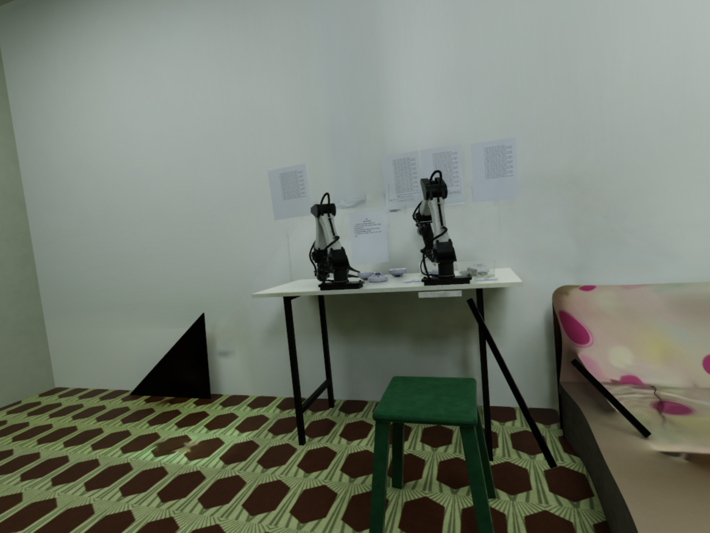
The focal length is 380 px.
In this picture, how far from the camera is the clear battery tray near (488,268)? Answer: about 1.61 m
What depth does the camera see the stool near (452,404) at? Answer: about 1.11 m
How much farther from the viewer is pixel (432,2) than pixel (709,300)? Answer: about 0.42 m
